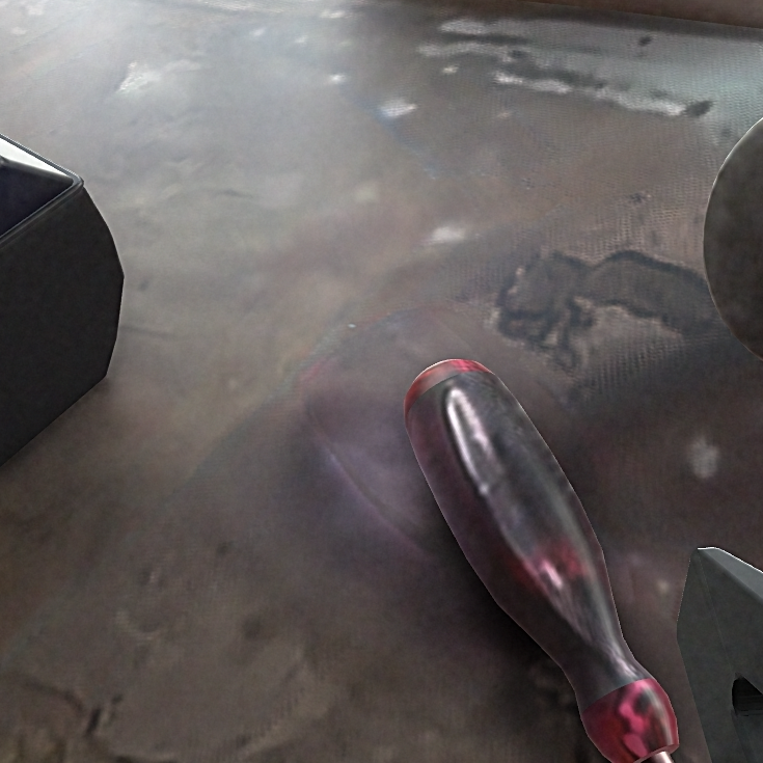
am I lined up on the surface at (491, 1) to within 5 cm
Answer:
No.
Question for the scene: gripper goes 5.9 cm ahead in its facing direction — is the red handled screwdriver still beyond it?
Answer:
Yes.
Are the gripper and the red handled screwdriver aligned to within 4.8 cm?
Answer:
No.
How far does the surface at (222, 375) sit from the gripper fingertips? Tell me briefly.
Answer:
Looks like 19.6 cm.
how far ahead along the gripper direction is the surface at (491, 1)
Tell me briefly.
Answer:
38.0 cm along the approach axis.
